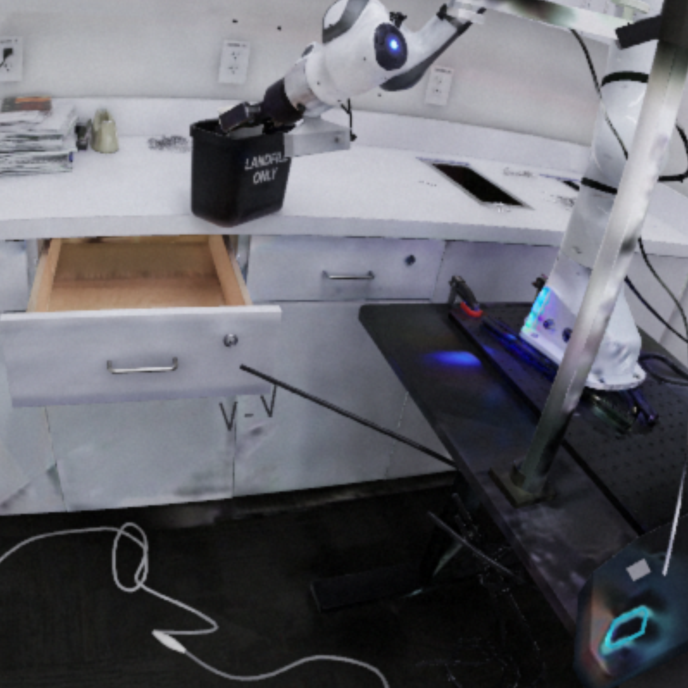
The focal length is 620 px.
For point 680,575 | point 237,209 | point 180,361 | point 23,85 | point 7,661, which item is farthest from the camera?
point 23,85

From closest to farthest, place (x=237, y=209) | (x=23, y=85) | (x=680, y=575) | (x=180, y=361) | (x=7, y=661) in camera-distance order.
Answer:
(x=680, y=575), (x=180, y=361), (x=237, y=209), (x=7, y=661), (x=23, y=85)

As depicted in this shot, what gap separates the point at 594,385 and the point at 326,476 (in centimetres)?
89.9

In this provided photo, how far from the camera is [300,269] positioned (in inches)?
48.51

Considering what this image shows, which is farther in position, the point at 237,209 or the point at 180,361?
the point at 237,209

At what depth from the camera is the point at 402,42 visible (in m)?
0.783

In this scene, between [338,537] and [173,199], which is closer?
[173,199]

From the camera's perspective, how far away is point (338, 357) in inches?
54.45

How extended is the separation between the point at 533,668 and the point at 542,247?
1.011m

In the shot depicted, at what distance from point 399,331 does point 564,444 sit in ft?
1.070

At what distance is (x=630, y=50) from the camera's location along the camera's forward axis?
70.1 centimetres

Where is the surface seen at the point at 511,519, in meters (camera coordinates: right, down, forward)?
(0.187, 0.198, 0.658)

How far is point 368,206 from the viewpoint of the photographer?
124.9cm

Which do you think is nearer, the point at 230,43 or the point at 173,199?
the point at 173,199

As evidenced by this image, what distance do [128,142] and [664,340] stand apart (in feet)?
5.378

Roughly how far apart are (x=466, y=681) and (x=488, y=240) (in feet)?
3.277

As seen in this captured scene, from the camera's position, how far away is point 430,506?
1.728 m

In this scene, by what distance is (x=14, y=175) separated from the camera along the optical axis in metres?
1.137

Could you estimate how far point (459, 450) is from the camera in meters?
0.751

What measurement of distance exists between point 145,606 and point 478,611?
813 millimetres

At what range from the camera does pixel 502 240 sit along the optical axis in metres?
1.312

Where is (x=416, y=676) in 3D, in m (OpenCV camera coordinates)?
(0.156, 0.749, 1.245)

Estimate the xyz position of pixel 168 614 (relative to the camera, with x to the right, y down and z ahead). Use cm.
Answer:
(-41.2, 61.7, 129.0)
